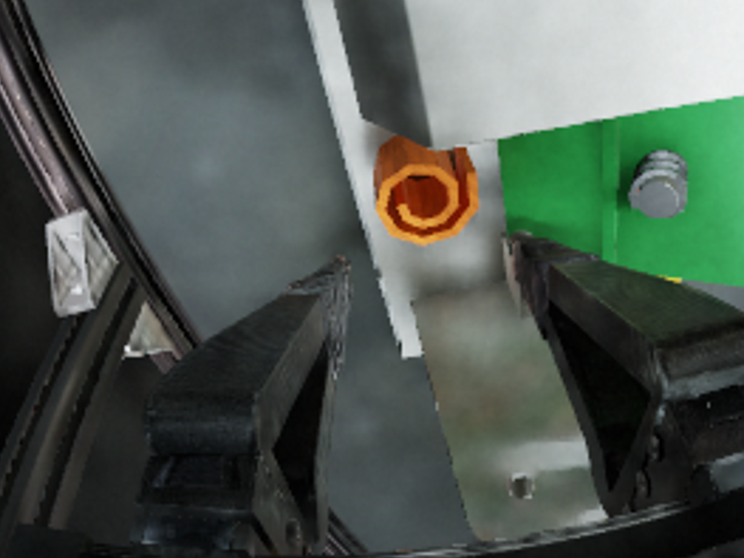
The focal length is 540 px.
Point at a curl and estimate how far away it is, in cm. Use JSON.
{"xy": [451, 208], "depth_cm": 17.3}
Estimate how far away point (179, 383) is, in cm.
8.0
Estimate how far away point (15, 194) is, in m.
0.175
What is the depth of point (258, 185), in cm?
20.9
